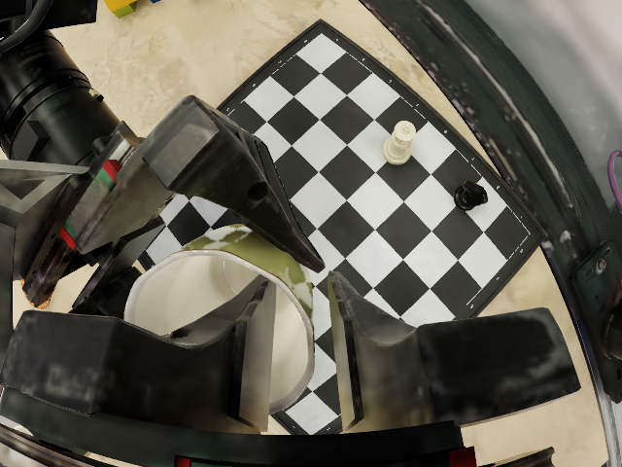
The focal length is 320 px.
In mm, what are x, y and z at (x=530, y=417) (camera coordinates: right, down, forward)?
(247, 207, 262)

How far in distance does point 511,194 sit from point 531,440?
287 mm

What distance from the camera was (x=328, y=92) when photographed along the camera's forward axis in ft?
0.93

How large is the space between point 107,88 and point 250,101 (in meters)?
0.23

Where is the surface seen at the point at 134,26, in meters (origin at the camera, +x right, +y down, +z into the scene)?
(-0.253, -0.297, 0.348)

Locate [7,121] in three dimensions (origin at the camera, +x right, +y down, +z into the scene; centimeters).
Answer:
(-13.3, -4.9, 9.0)

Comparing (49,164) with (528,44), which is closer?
(49,164)

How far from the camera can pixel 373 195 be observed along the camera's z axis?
275mm

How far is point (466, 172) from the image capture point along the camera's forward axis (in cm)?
26.5

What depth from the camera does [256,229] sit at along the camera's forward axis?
133 millimetres

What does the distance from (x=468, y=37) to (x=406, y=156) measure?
180mm

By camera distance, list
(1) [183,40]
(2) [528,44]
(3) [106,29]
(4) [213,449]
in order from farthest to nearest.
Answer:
1. (3) [106,29]
2. (1) [183,40]
3. (2) [528,44]
4. (4) [213,449]

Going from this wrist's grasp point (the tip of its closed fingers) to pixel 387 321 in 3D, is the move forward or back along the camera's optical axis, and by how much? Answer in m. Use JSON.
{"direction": "back", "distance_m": 0.060}

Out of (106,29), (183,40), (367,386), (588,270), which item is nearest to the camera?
(367,386)

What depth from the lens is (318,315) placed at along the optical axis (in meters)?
0.28

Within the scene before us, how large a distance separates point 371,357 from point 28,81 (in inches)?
6.56

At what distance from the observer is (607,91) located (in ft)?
0.84

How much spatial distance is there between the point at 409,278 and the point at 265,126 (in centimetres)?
19.0

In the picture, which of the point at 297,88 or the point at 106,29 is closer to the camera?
the point at 297,88

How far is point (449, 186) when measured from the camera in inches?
10.49

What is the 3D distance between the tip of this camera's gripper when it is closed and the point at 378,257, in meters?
0.14

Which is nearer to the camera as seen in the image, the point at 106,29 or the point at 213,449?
the point at 213,449

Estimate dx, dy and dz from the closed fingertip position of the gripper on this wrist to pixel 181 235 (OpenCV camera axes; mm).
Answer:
(-121, -13, 154)

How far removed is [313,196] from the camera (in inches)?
11.09

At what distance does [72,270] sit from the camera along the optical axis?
4.79 inches

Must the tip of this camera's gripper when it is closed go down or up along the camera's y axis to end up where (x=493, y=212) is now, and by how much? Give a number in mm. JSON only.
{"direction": "up", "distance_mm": 35}

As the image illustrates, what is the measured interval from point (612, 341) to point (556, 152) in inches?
8.30
